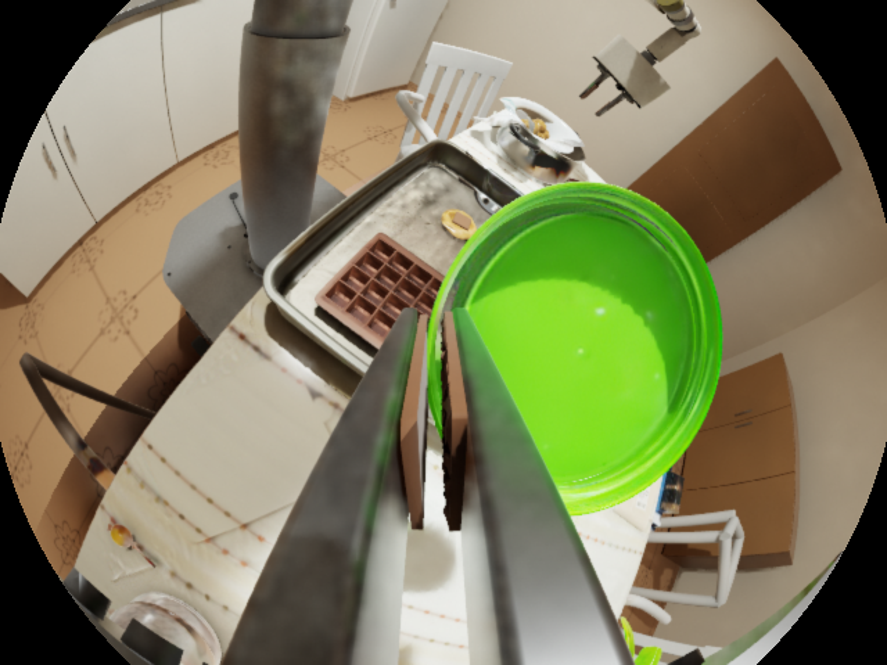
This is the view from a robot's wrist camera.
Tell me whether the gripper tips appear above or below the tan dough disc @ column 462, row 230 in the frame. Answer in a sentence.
The gripper tips appear below the tan dough disc @ column 462, row 230 in the frame.
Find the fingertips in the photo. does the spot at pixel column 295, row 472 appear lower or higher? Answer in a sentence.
In the photo, the spot at pixel column 295, row 472 appears lower than the fingertips.
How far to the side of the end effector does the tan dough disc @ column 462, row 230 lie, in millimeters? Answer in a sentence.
In the left-right direction, the tan dough disc @ column 462, row 230 is displaced from the claw by 37 mm to the right.
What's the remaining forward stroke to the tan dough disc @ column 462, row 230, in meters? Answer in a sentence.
The forward offset of the tan dough disc @ column 462, row 230 from the gripper's fingertips along the approach axis is 0.405 m.
